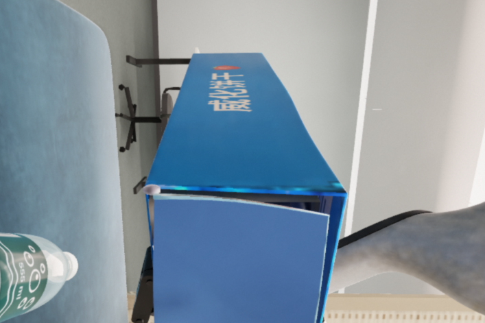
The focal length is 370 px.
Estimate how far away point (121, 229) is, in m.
0.74
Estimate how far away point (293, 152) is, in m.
0.11
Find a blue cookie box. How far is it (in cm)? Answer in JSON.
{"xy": [243, 134], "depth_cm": 12.1}
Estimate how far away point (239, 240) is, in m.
0.09
